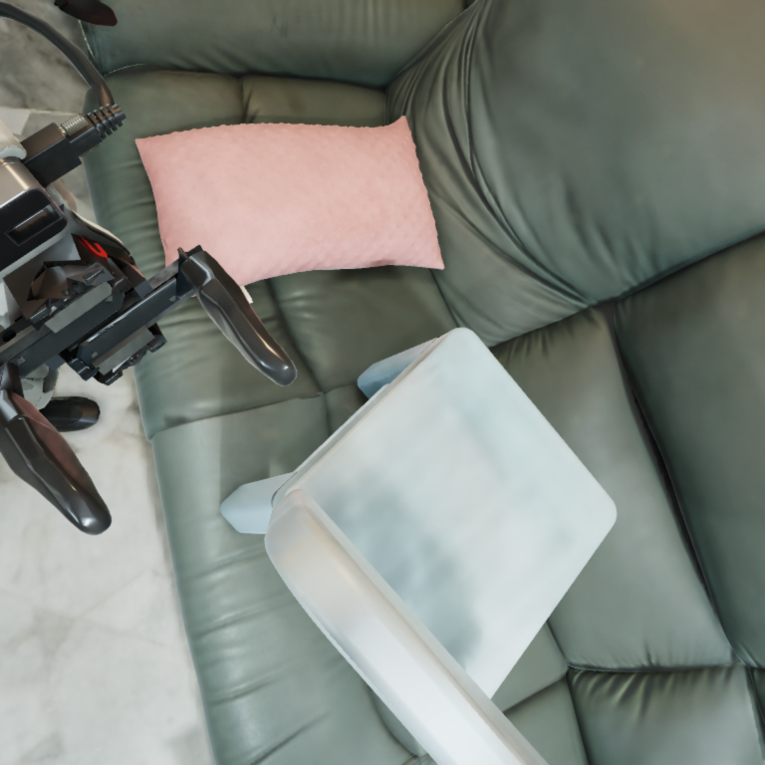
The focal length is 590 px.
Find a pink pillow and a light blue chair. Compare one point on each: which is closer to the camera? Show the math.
Pink pillow: at (263, 213), depth ≈ 84.4 cm
Light blue chair: at (513, 516), depth ≈ 64.9 cm
Depths: 64.9 < 84.4
Closer: light blue chair
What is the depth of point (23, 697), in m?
1.07
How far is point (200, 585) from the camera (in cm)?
81.4
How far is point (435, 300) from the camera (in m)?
1.05
